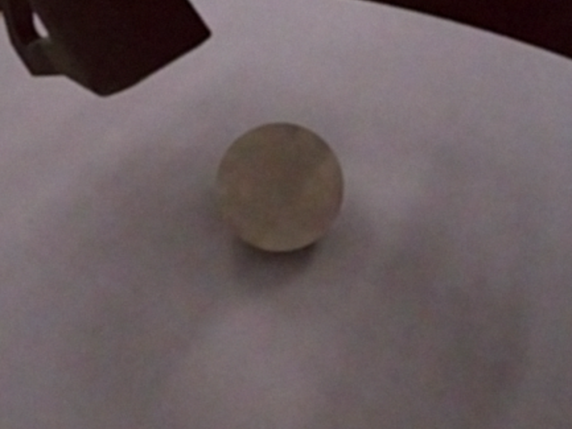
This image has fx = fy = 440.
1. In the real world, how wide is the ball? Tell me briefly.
I'd estimate 38 millimetres.
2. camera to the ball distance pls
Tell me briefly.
The camera is 117 millimetres from the ball.
